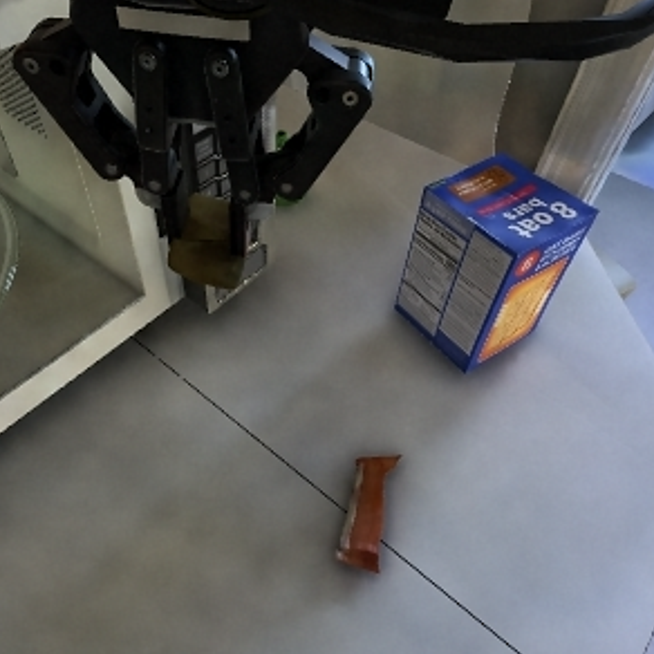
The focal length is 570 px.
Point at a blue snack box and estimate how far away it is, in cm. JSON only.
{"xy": [502, 238], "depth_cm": 39.6}
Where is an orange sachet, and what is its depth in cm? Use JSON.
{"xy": [350, 547], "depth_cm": 38.2}
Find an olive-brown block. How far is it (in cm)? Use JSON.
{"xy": [193, 263], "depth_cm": 26.8}
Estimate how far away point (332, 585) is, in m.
0.379
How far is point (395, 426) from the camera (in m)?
0.458
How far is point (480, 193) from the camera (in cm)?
43.5
